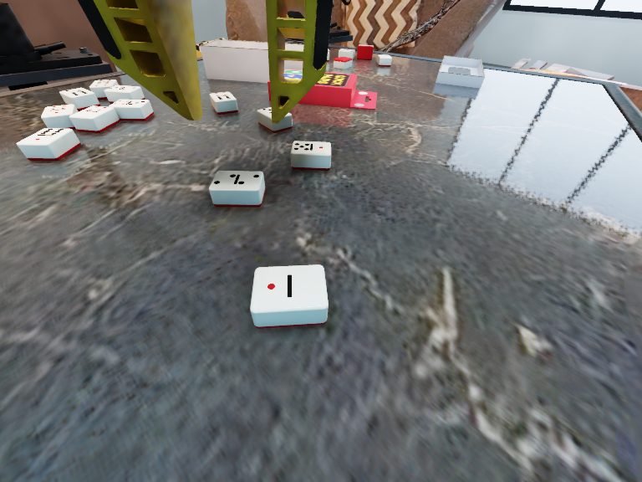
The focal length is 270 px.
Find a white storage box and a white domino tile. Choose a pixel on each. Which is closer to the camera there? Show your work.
White storage box: pixel (227, 58), depth: about 35.6 cm
White domino tile: pixel (278, 289), depth: about 10.3 cm
Comparison: 10.3 < 35.6
Closer to the camera: white domino tile
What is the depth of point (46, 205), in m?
0.158
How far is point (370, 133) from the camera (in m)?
0.252
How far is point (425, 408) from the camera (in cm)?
8.7
